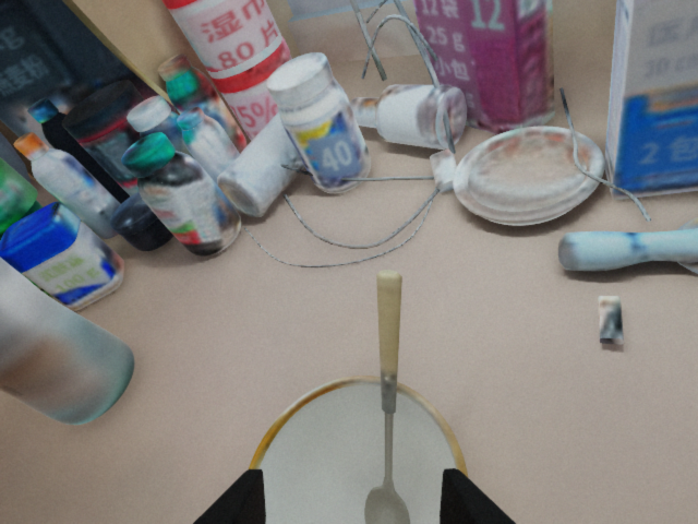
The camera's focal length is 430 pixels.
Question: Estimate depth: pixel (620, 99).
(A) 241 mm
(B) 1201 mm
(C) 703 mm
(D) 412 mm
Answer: A

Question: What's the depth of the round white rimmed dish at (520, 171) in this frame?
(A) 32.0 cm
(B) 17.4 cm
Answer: A

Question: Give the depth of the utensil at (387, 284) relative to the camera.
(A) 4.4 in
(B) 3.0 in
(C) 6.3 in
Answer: C

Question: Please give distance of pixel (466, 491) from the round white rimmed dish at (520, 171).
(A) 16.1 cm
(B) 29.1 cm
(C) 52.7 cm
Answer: B

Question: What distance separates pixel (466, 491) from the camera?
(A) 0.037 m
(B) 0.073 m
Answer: B

